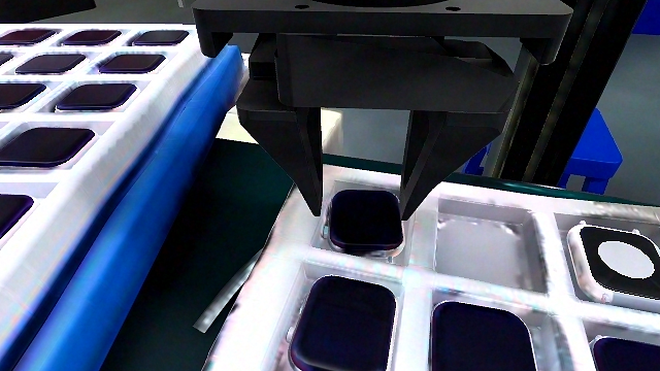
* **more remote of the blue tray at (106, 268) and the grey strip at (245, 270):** the grey strip
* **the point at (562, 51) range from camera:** 48.9 centimeters
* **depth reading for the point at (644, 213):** 18.4 centimeters
